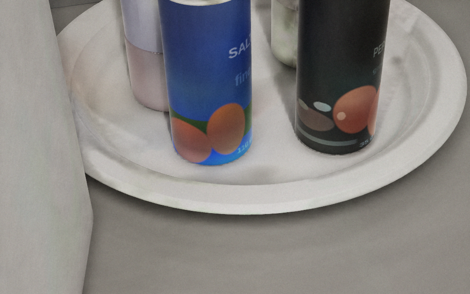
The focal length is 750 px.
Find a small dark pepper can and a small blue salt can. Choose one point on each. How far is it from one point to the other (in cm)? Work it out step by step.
Small dark pepper can: at (327, 122), depth ≈ 35.8 cm
Small blue salt can: at (220, 64), depth ≈ 32.9 cm
Difference in the image plane ≈ 5.6 cm
Depth difference = 35.8 - 32.9 = 2.9 cm
Distance = √(difference in the image plane² + depth difference²) = √(5.6² + 2.9²) = 6.3 cm
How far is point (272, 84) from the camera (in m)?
0.42
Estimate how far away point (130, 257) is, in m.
0.33
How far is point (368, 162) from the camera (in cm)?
34.4
